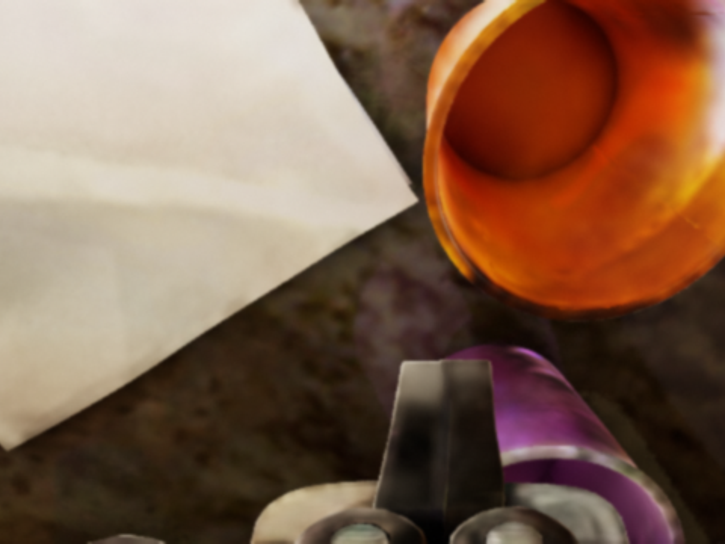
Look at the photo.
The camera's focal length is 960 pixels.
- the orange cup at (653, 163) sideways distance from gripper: 5.4 centimeters to the right
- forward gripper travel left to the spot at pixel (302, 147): 16.1 centimeters
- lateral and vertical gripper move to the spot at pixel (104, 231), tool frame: 10.2 centimeters to the left and 2.0 centimeters down
